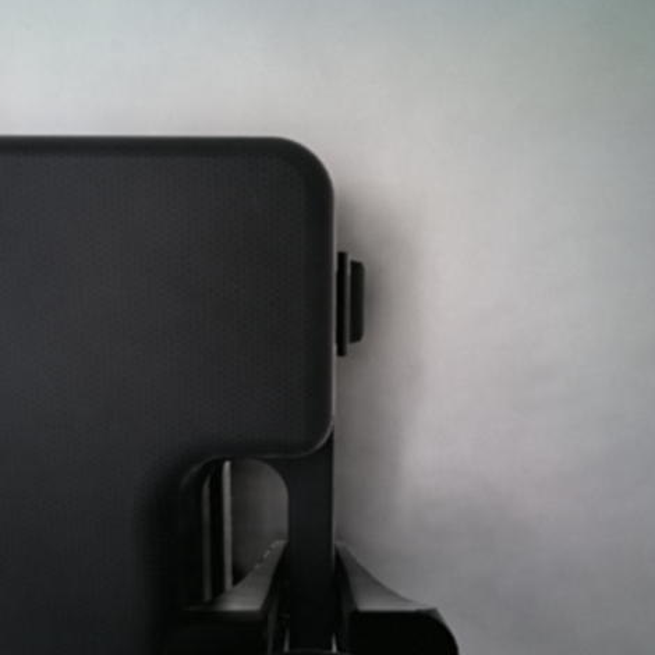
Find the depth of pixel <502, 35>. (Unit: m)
About 0.144 m from the camera.
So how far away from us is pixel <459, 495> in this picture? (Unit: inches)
Roughly 6.4 in from the viewpoint.
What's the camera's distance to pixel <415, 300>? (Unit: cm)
Pixel <415, 300> sits about 15.3 cm away.
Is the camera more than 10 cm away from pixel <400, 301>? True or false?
true
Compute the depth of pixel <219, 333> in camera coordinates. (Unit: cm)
The depth is 9.7 cm.
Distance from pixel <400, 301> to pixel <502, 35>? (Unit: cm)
Around 10.0 cm.
